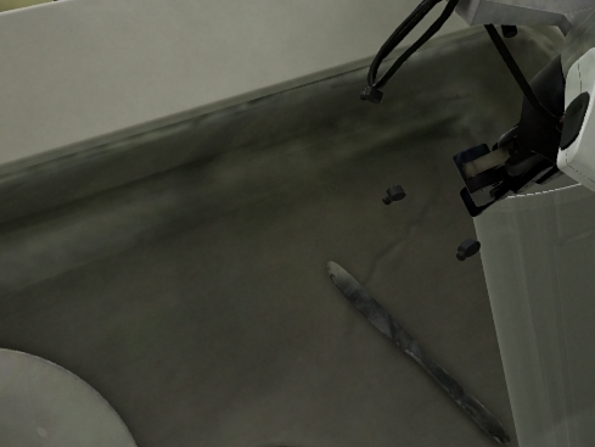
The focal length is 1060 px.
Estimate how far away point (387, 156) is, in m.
0.955
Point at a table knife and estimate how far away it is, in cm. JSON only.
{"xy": [377, 314], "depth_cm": 89.0}
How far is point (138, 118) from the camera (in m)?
0.694
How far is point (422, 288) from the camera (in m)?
0.924
